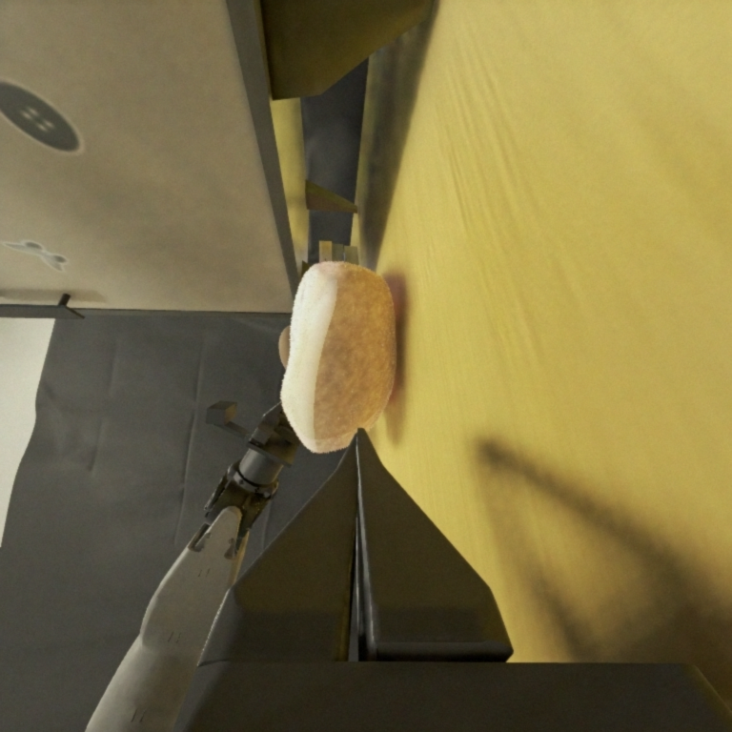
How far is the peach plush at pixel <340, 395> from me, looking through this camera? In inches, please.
8.2in
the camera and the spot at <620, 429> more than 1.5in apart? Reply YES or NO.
YES
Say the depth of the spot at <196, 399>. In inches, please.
43.7in
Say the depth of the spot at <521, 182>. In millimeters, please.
90mm
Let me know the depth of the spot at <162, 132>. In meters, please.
0.199m
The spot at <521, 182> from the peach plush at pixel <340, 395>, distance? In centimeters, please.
17.0cm
